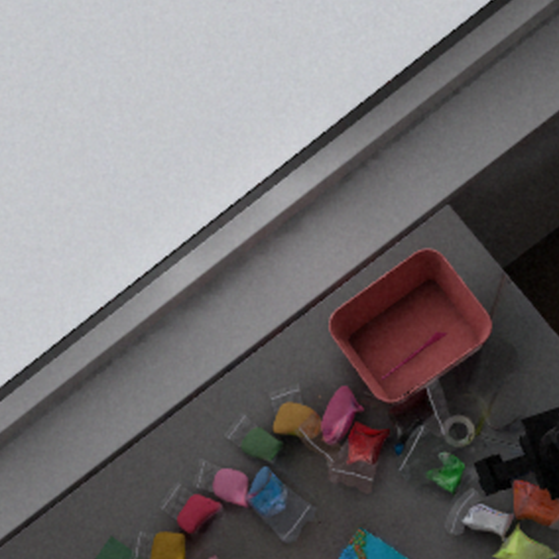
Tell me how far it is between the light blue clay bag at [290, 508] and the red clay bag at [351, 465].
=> 0.10 m
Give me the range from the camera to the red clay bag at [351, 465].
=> 1.44 m
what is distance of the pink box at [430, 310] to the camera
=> 1.48 m
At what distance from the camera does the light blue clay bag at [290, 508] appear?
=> 1.44 m
